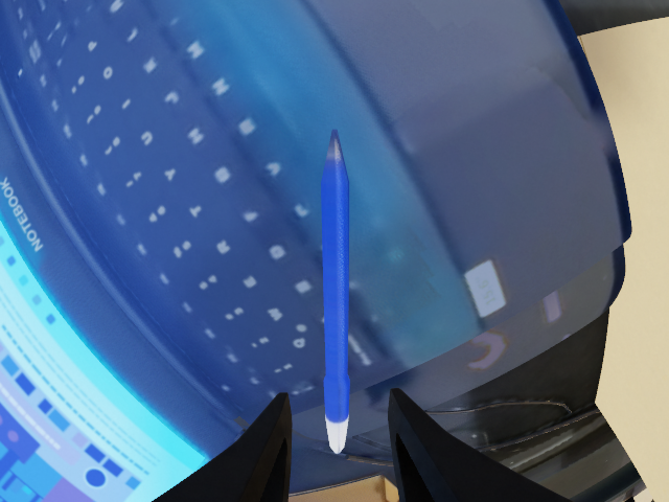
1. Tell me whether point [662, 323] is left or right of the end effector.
Hmm, right.
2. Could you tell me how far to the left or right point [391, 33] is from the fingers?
It's 1.8 cm right.
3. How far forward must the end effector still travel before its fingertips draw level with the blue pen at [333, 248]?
2.9 cm ahead.
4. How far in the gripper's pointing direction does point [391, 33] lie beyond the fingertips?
3.3 cm from the fingertips.
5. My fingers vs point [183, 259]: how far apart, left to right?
6.4 cm left, more or less.
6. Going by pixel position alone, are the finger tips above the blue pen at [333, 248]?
No.
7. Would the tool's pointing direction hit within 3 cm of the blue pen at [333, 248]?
No
